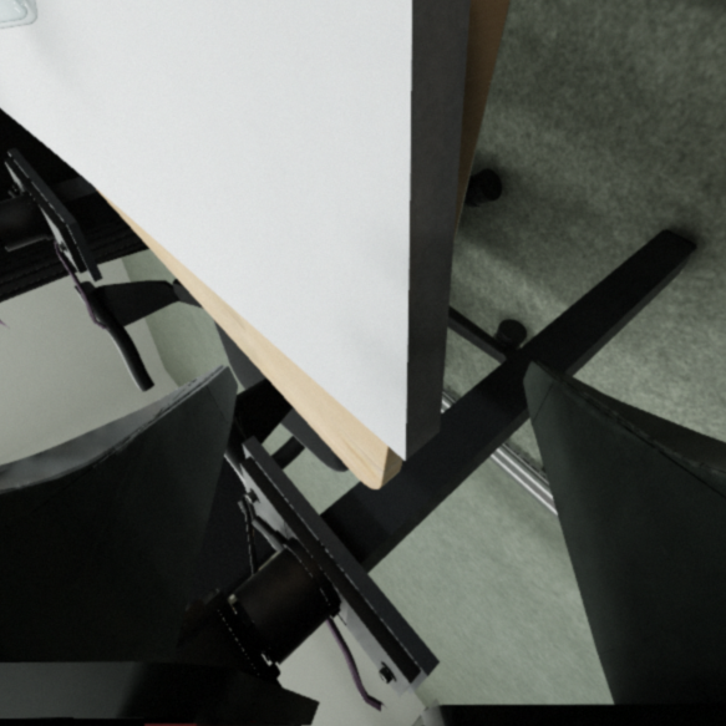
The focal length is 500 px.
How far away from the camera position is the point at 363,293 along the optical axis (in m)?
0.176

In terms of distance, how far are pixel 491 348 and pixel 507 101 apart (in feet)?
1.532

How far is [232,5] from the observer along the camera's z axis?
14.8cm

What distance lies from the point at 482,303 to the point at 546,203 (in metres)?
0.303

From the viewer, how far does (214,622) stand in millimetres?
362

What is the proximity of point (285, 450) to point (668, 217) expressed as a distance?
857 mm

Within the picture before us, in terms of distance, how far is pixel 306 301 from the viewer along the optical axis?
216mm

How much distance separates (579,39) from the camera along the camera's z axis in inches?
26.31

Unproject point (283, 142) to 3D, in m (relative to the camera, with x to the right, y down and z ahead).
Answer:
(-0.027, -0.076, 0.166)

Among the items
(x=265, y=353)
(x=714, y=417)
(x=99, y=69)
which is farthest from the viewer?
(x=714, y=417)

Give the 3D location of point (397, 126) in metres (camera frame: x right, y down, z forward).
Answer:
(0.009, -0.060, 0.121)

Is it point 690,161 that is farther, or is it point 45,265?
point 45,265

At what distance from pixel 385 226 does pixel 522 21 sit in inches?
30.79

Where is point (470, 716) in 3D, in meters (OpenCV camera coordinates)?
(0.014, 0.045, 0.068)

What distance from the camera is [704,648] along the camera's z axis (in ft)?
0.250

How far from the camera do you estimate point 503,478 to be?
4.677 feet

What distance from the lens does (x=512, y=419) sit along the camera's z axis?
0.503m

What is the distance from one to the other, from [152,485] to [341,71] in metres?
0.110

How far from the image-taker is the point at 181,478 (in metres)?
0.117

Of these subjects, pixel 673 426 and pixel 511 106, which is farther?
pixel 511 106

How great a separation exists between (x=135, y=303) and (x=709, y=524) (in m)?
1.136

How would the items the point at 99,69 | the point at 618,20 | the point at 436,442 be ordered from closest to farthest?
the point at 99,69, the point at 436,442, the point at 618,20

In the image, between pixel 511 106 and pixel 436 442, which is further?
pixel 511 106
